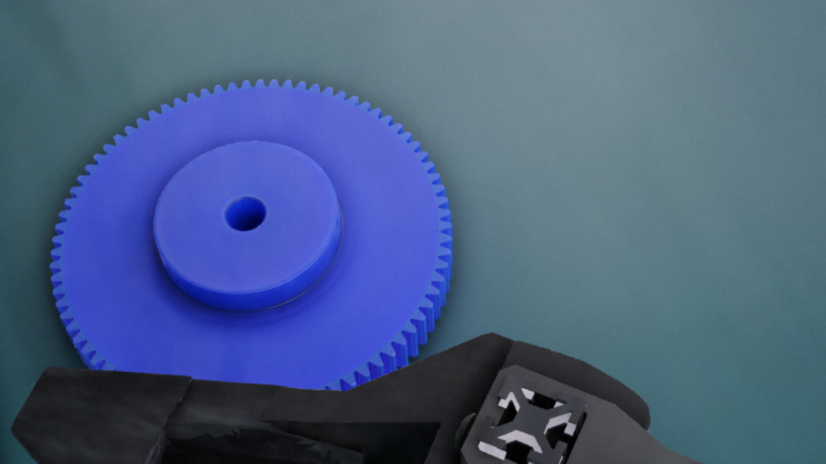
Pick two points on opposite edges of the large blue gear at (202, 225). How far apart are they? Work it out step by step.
Actual size ≈ 12.3 cm
Edges: (59, 213), (452, 248)
Size in pixels = sqrt((452 - 59)^2 + (248 - 213)^2) = 395 px
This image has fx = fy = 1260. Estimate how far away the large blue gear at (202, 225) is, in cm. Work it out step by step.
Distance = focal length * actual size / size in pixels = 1260 * 12.3 / 395 = 39.2 cm
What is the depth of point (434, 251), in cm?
37.7
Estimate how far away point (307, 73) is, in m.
0.443
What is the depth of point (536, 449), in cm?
15.4
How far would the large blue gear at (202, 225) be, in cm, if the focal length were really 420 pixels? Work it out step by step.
Distance = focal length * actual size / size in pixels = 420 * 12.3 / 395 = 13.1 cm
